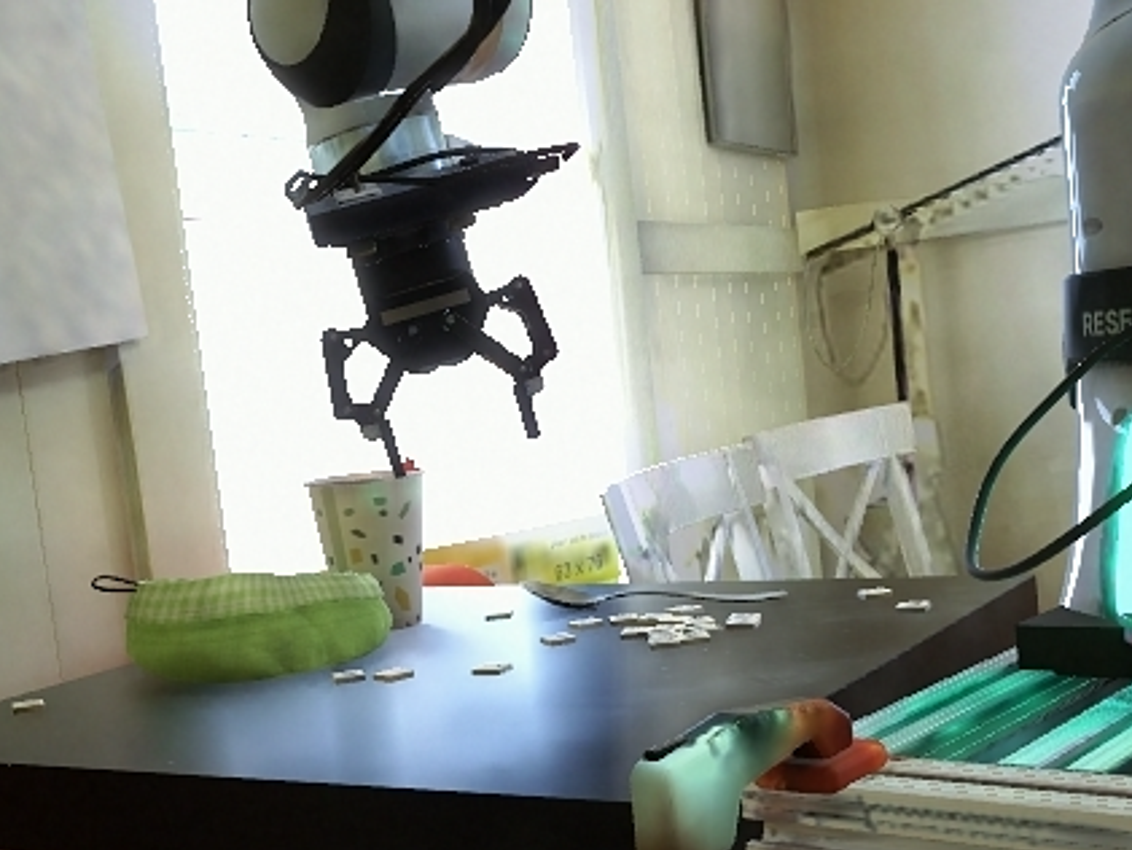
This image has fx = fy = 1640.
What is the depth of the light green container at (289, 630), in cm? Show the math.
Real span ≈ 17.0 cm
Opposite edges: (126, 630), (391, 621)
Span in the image = √((391 - 126)² + (630 - 621)²) = 265 px
Distance from the camera = focal length × real span / span in the image = 1640 × 17.0 / 265 = 105.2 cm
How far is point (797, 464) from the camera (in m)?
2.718
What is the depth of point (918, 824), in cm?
50.3
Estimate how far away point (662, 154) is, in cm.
270.2
